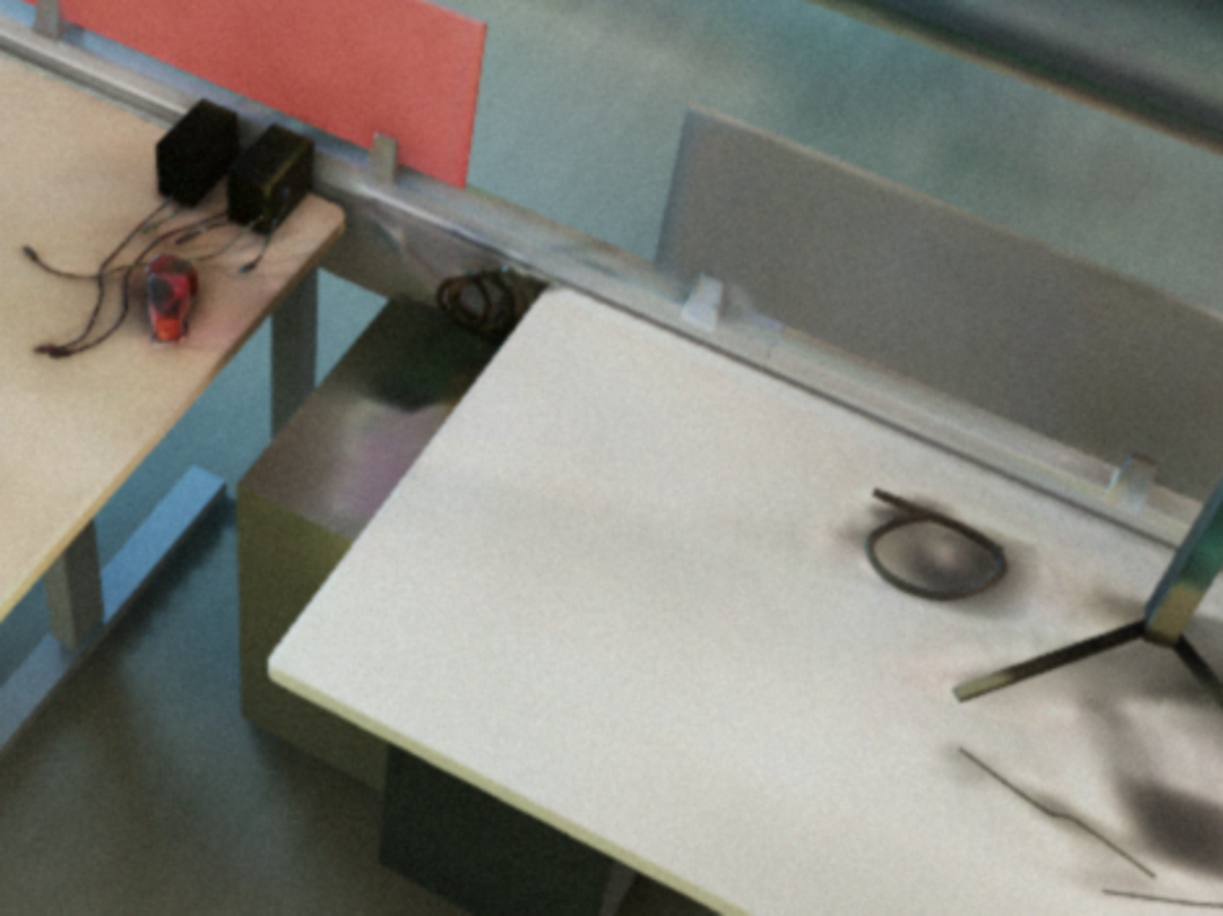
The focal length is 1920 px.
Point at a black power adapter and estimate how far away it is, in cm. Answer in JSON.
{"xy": [214, 149], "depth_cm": 281.5}
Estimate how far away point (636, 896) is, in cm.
295.1
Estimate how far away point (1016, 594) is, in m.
2.452
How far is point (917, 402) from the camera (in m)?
2.620
